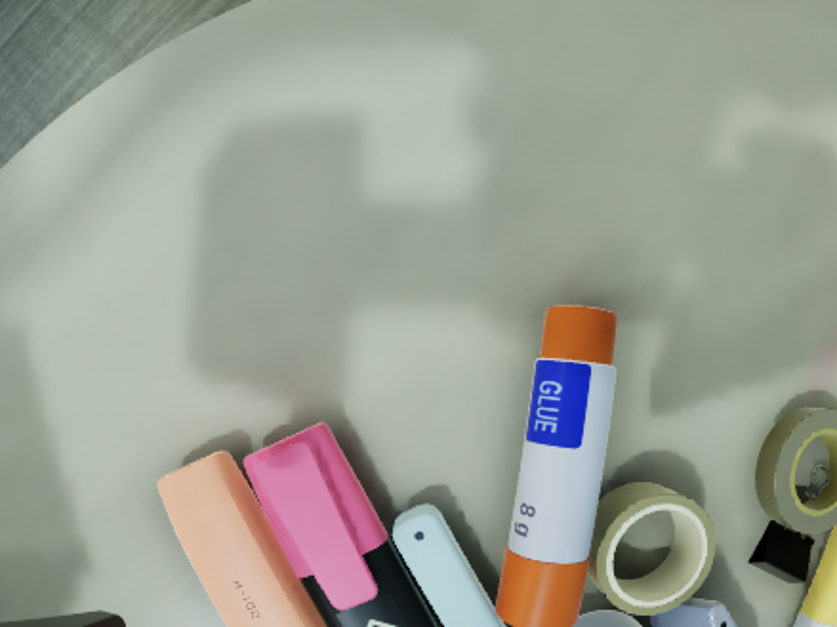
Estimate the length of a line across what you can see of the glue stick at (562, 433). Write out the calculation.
True size ≈ 2.0 cm
Opposite edges: (526, 428), (608, 440)
Size in pixels = √((608 − 526)² + (440 − 428)²) = 83 px
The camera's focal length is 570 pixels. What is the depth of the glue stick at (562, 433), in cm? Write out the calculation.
Depth = focal length × true size ÷ size in pixels = 570 × 2.0 ÷ 83 = 13.7 cm
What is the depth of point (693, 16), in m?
0.168
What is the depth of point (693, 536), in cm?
13.0
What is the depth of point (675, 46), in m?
0.165
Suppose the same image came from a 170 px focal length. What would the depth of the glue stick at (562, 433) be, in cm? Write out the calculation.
Depth = focal length × true size ÷ size in pixels = 170 × 2.0 ÷ 83 = 4.1 cm
